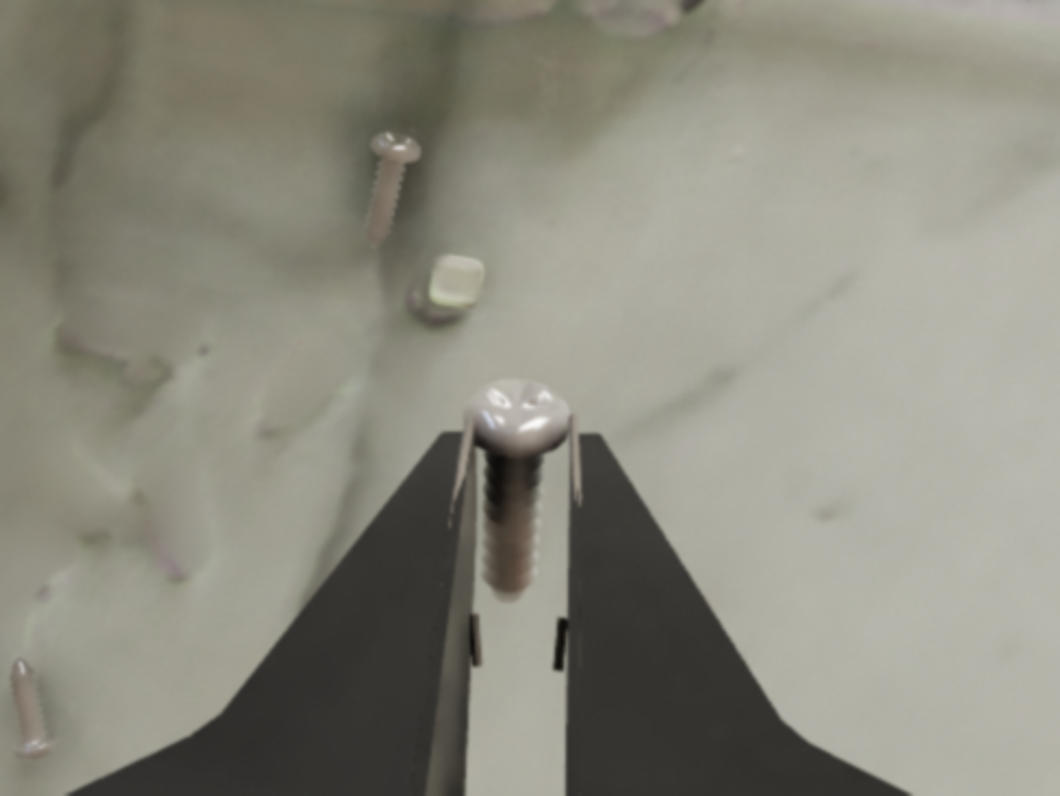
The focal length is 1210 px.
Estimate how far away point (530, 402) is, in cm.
6.8
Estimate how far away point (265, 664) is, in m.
0.043
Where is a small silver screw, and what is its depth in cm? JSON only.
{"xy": [532, 417], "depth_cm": 6.6}
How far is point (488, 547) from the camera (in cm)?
7.1
